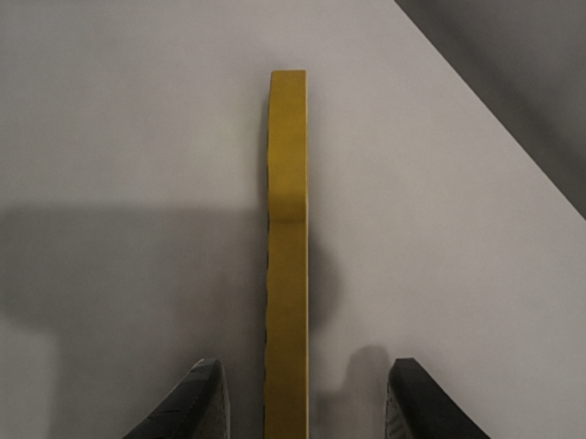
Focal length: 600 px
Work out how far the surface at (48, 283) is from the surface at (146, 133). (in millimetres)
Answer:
45mm
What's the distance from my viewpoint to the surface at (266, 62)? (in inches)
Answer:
6.5in
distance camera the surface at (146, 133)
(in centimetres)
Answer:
15.8cm
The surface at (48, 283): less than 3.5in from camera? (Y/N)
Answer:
N
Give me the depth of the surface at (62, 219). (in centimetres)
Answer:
14.9cm
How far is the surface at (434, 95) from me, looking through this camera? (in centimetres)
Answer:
15.9cm
